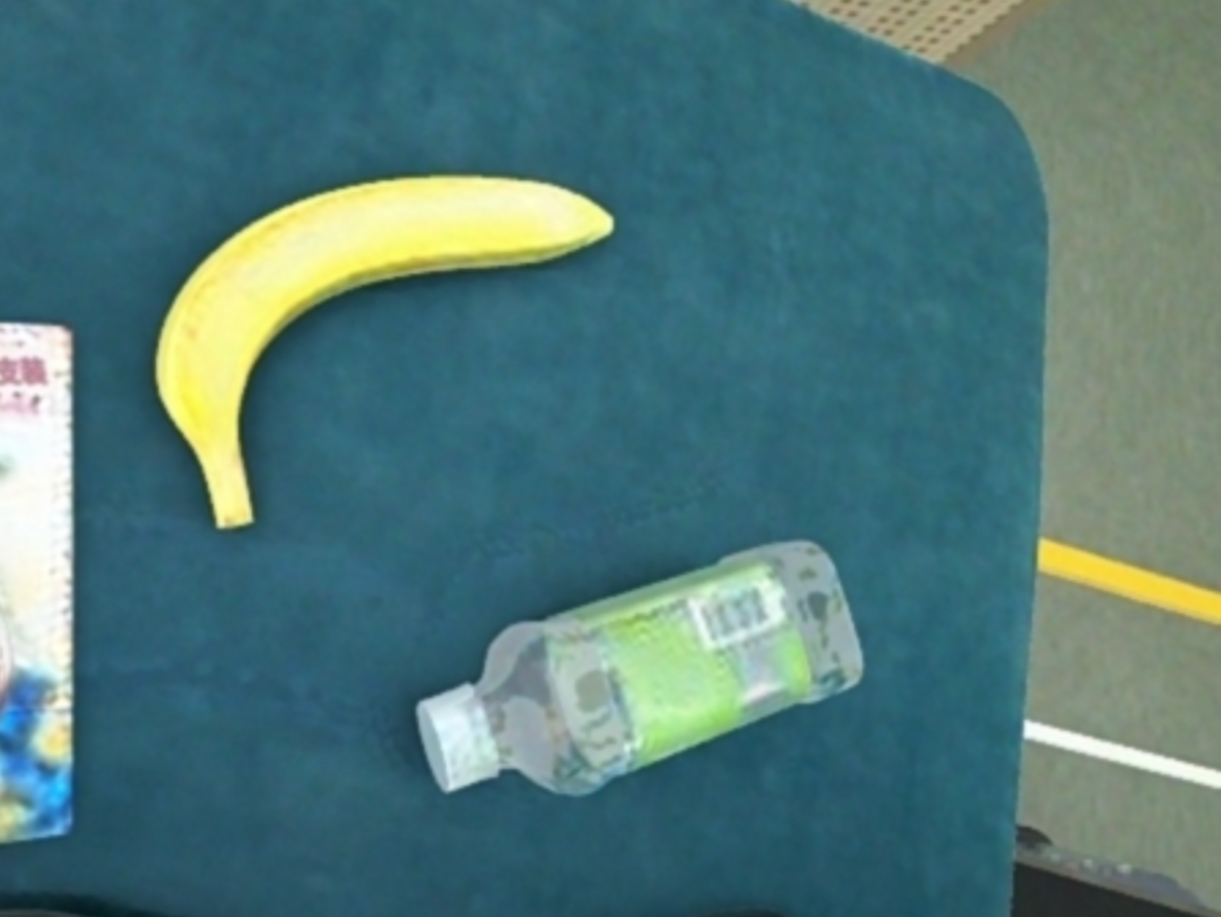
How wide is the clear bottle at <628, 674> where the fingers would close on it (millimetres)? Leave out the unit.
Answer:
56
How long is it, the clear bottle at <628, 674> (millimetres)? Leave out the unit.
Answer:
138
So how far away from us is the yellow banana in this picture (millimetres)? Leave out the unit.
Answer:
353
